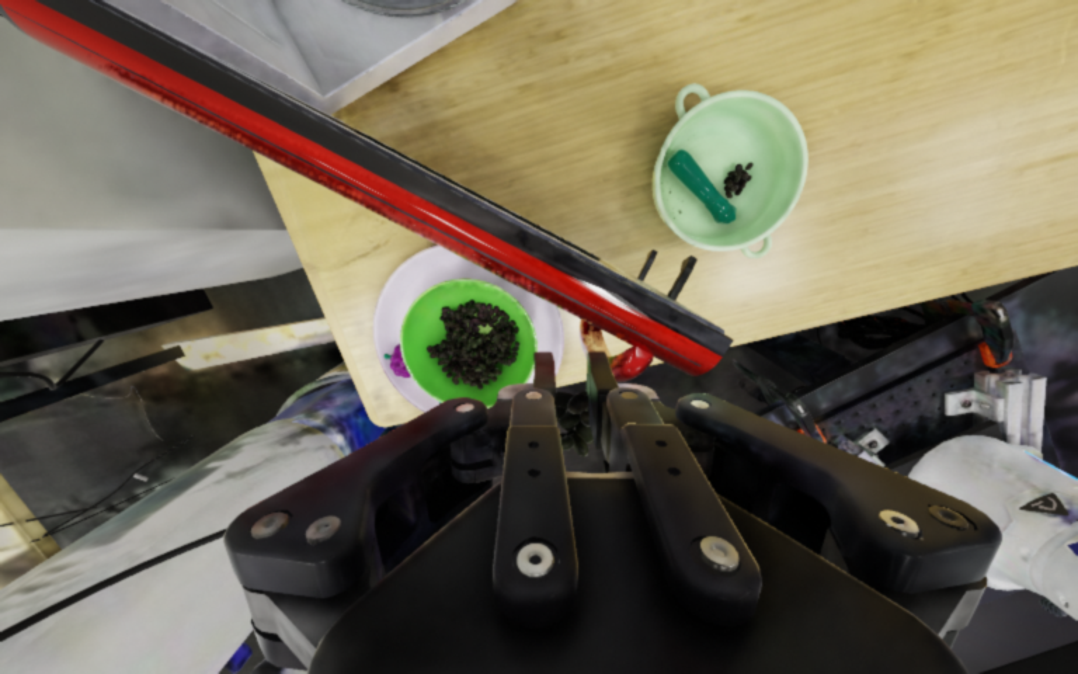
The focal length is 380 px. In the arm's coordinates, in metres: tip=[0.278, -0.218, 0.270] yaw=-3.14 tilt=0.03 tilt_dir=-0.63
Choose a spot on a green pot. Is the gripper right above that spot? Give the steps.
Green pot: pixel (724, 146)
Going straight down, the gripper lands at: (556, 272)
Error right in the picture ≈ 0.191 m
Error up in the picture ≈ 0.145 m
Picture right, in the arm's axes = (cos(yaw), sin(yaw)) = (cos(-3.14), sin(-3.14)) = (-1.000, -0.002)
Picture up, in the arm's axes = (-sin(yaw), cos(yaw)) = (0.002, -1.000)
Move = error right × picture right + error up × picture up = 0.191 × (-1.000, -0.002) + 0.145 × (0.002, -1.000) = (-0.191, -0.145) m
Target = tip + move = (0.278, -0.218) + (-0.191, -0.145) = (0.087, -0.363) m
Distance to move = √((-0.191)² + (-0.145)²) = 0.240 m
Lined up (within 0.02 m)? 0.240 ≥ 0.02, so no
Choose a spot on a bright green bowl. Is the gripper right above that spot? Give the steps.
Bright green bowl: pixel (416, 322)
Going straight down, the gripper lands at: (556, 272)
Error right in the picture ≈ -0.168 m
Error up in the picture ≈ -0.054 m
Picture right, in the arm's axes = (cos(yaw), sin(yaw)) = (cos(-3.14), sin(-3.14)) = (-1.000, -0.002)
Picture up, in the arm's axes = (-sin(yaw), cos(yaw)) = (0.002, -1.000)
Move = error right × picture right + error up × picture up = -0.168 × (-1.000, -0.002) + (-0.054) × (0.002, -1.000) = (0.168, 0.054) m
Target = tip + move = (0.278, -0.218) + (0.168, 0.054) = (0.446, -0.164) m
Distance to move = √(0.168² + 0.054²) = 0.176 m
Lined up (within 0.02 m)? 0.176 ≥ 0.02, so no
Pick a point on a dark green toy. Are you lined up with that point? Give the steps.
Dark green toy: pixel (687, 164)
Going straight down, the gripper lands at: (556, 272)
Error right in the picture ≈ 0.142 m
Error up in the picture ≈ 0.122 m
Picture right, in the arm's axes = (cos(yaw), sin(yaw)) = (cos(-3.14), sin(-3.14)) = (-1.000, -0.002)
Picture up, in the arm's axes = (-sin(yaw), cos(yaw)) = (0.002, -1.000)
Move = error right × picture right + error up × picture up = 0.142 × (-1.000, -0.002) + 0.122 × (0.002, -1.000) = (-0.142, -0.122) m
Target = tip + move = (0.278, -0.218) + (-0.142, -0.122) = (0.136, -0.340) m
Distance to move = √((-0.142)² + (-0.122)²) = 0.187 m
Lined up (within 0.02 m)? 0.187 ≥ 0.02, so no
